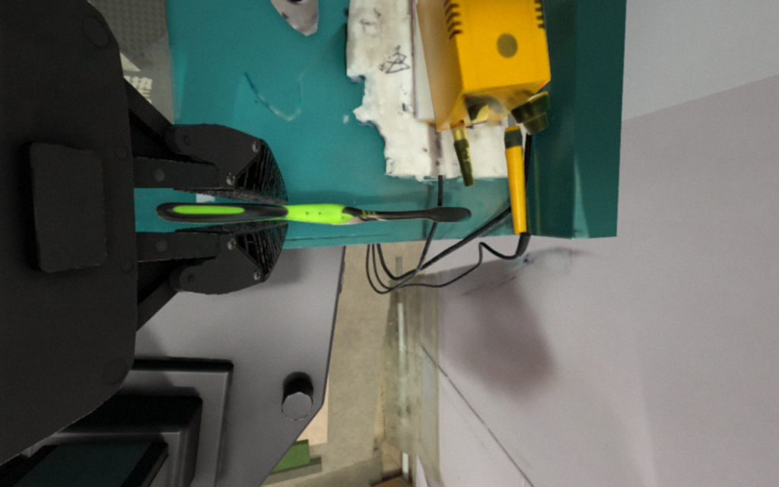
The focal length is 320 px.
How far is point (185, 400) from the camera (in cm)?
50.2
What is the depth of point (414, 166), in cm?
22.3
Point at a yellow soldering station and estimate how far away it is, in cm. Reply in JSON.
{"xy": [491, 80], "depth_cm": 18.0}
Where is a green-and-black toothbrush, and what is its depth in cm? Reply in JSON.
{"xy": [453, 216], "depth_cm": 20.7}
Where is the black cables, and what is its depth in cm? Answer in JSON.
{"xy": [429, 240], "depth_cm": 23.1}
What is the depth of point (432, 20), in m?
0.19
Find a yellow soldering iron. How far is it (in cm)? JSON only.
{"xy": [517, 166], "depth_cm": 22.8}
